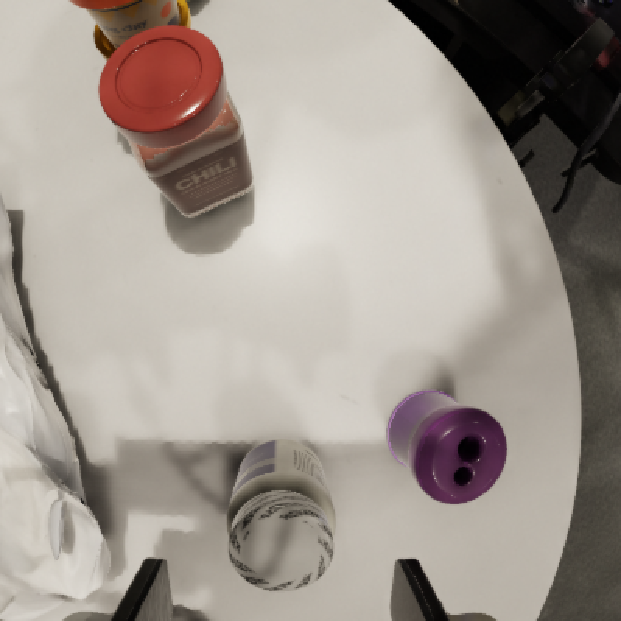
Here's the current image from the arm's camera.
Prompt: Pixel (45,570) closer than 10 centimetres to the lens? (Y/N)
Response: N

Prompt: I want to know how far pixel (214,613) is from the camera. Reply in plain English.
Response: Pixel (214,613) sits about 22.8 centimetres away.

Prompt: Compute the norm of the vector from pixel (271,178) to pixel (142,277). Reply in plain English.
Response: Estimated: 8.9 centimetres.

